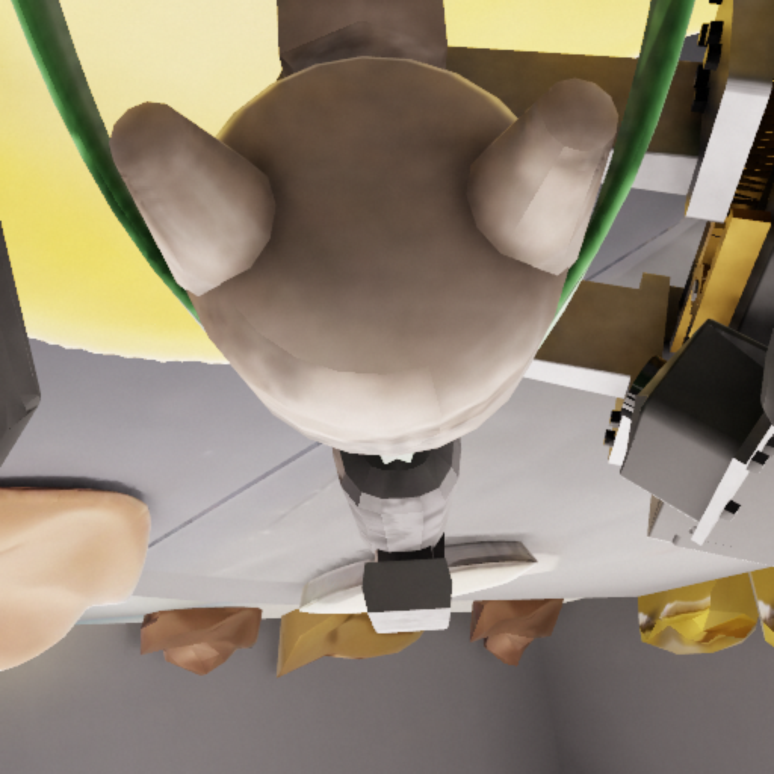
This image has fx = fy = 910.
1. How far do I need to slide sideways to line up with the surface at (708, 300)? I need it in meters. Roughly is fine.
0.05 m right, roughly.
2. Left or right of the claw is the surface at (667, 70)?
I'm going with right.
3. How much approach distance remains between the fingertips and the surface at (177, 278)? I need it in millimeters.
The surface at (177, 278) is 5 mm ahead.
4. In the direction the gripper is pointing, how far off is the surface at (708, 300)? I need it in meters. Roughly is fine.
Approximately 0.07 m.
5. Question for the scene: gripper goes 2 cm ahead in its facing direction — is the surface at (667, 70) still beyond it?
Yes
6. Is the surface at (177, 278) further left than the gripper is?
Yes
